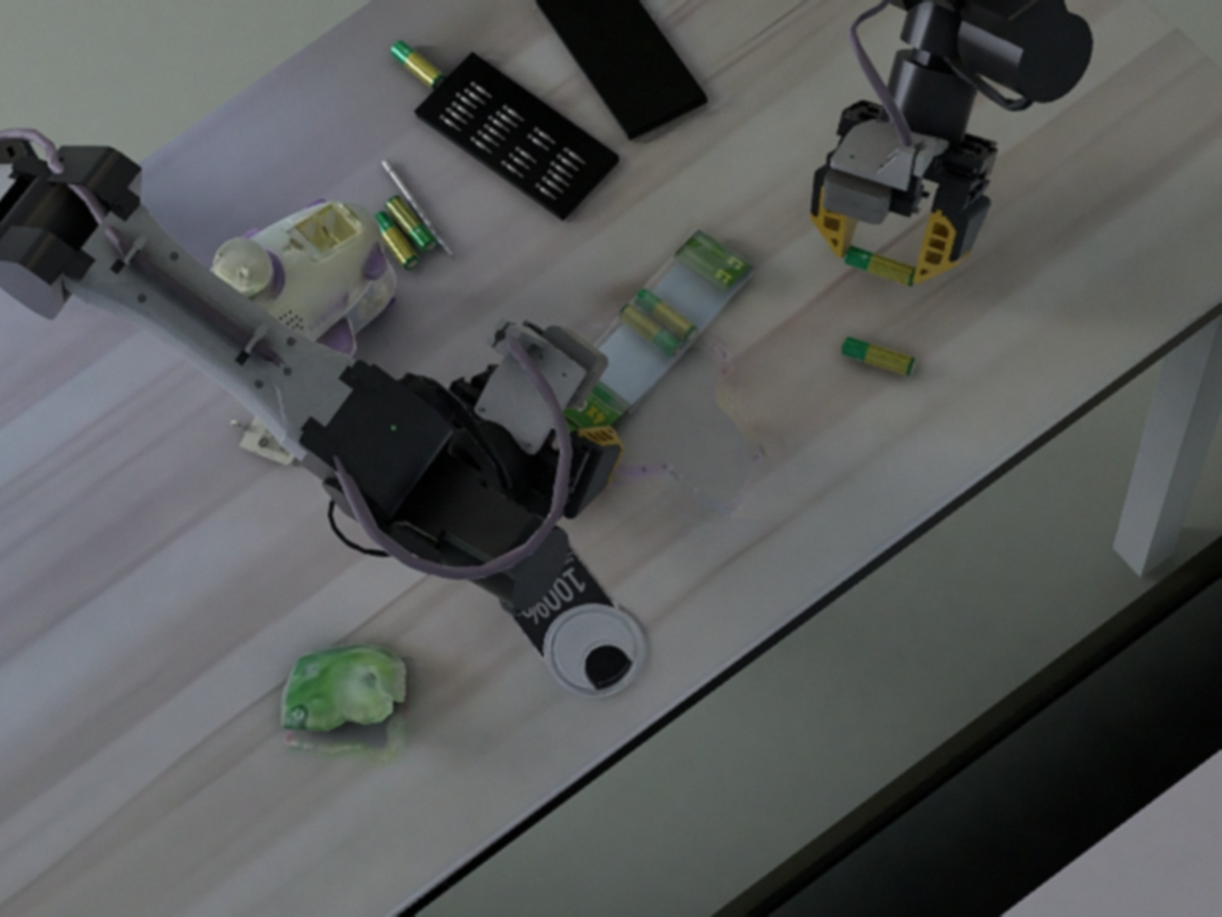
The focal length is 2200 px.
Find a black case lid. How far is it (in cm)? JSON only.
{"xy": [656, 88], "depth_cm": 160.4}
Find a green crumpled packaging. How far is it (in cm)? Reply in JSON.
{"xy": [352, 674], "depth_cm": 146.1}
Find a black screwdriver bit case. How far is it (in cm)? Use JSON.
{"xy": [522, 145], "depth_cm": 161.0}
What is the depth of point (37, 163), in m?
1.387
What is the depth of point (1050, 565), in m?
2.165
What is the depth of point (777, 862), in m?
2.110
